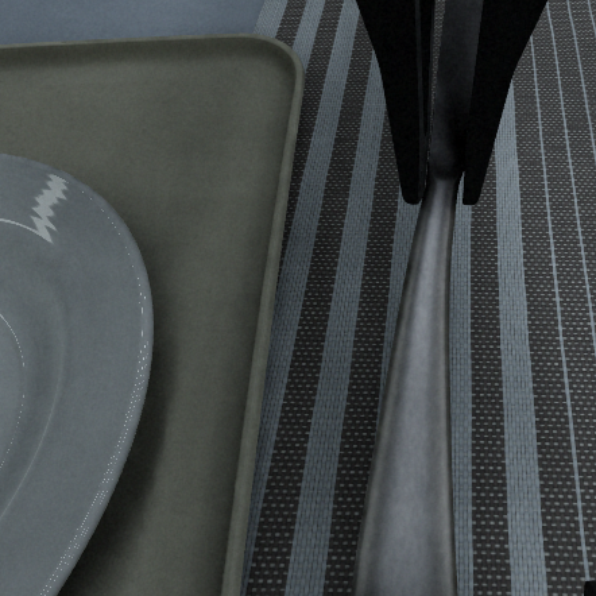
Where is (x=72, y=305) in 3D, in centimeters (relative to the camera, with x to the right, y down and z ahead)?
(-7.0, -0.2, 22.9)

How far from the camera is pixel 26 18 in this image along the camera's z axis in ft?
1.226

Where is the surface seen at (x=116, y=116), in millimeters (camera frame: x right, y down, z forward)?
(-87, -94, 313)

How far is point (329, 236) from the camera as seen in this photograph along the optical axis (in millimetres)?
259

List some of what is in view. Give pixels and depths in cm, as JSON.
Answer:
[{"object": "silver table knife", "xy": [393, 592], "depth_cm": 10.6}]

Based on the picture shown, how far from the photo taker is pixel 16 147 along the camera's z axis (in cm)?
31.5

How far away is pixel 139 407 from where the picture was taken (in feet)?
0.655

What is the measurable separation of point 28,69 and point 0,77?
0.047ft

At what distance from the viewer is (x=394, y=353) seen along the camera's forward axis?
0.400ft

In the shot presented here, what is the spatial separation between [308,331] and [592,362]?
0.355 feet

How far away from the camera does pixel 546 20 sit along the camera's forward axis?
0.294 meters

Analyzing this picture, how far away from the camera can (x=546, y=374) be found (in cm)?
21.3

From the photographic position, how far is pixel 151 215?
0.279m
